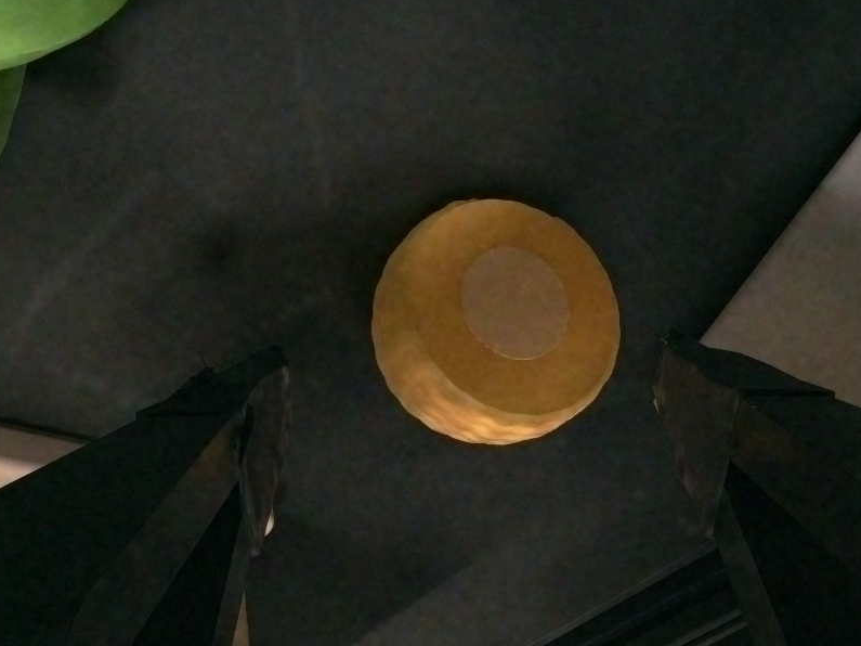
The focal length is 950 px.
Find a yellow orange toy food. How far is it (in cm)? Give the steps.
Pixel: (521, 360)
Edges: (372, 316), (619, 327)
Span in the image = sqrt((619 - 372)^2 + (327 - 316)^2) = 247 px
Actual span ≈ 3.8 cm
Depth = focal length * actual span / span in the image = 950 * 3.8 / 247 = 14.6 cm
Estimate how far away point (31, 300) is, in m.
0.152
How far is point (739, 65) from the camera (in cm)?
14.7
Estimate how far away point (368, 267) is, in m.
0.164
